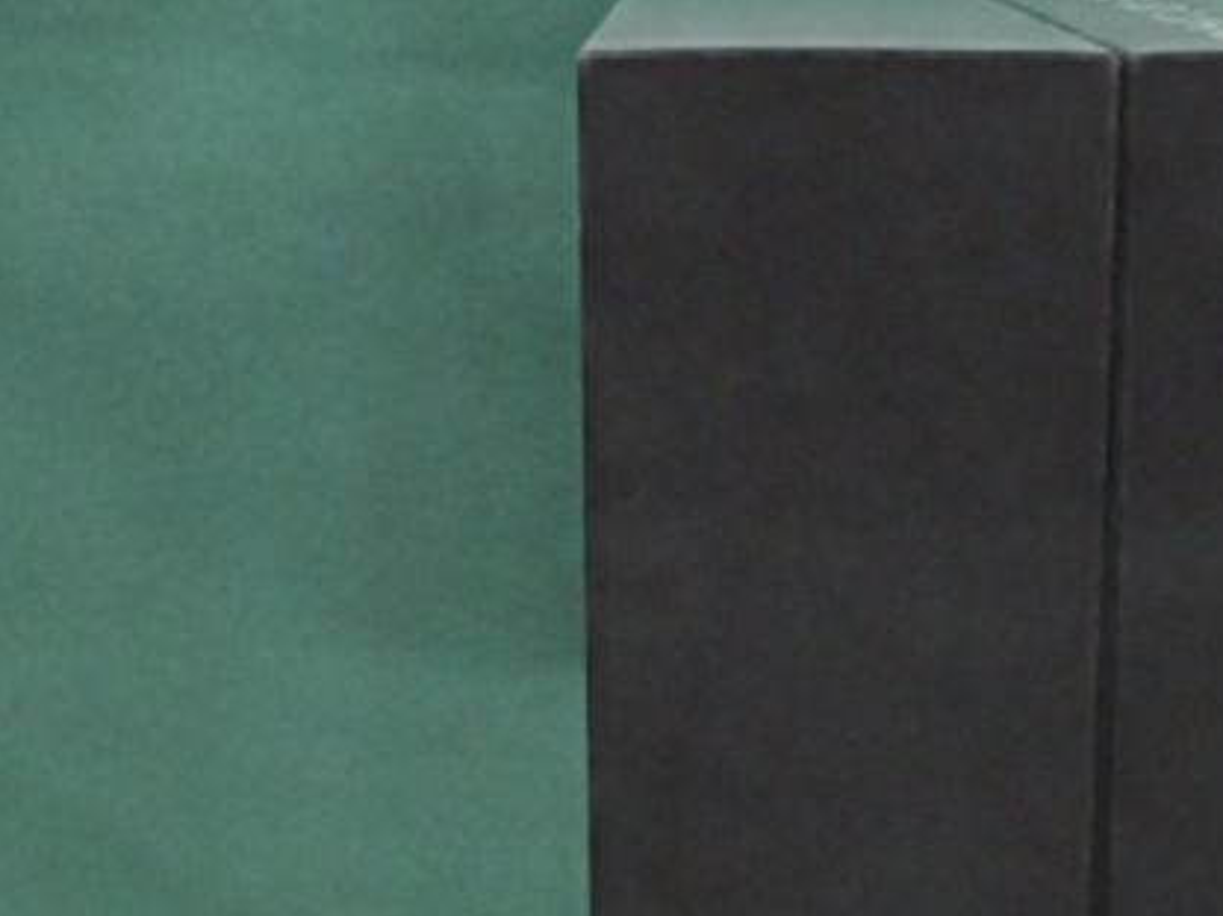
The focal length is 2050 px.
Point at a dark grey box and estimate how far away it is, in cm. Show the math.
Location: (829, 899)
Edges: (584, 550), (1110, 550)
Size in the image = 1110 - 584 = 526 px
True size: about 3.1 cm
Depth = focal length * true size / size in the image = 2050 * 3.1 / 526 = 12.1 cm
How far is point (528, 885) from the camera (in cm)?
28.7
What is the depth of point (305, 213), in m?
0.27
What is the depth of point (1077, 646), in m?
0.12
